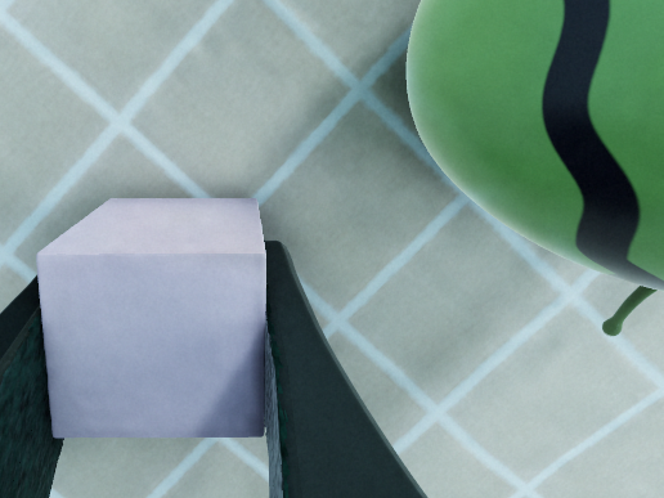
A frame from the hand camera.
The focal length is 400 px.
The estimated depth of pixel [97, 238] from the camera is 7 cm.
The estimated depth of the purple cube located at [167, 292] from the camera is 6 cm.
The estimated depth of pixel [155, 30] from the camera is 8 cm.
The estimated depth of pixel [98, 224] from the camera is 7 cm.
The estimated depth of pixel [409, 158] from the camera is 11 cm.
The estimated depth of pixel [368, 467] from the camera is 5 cm.
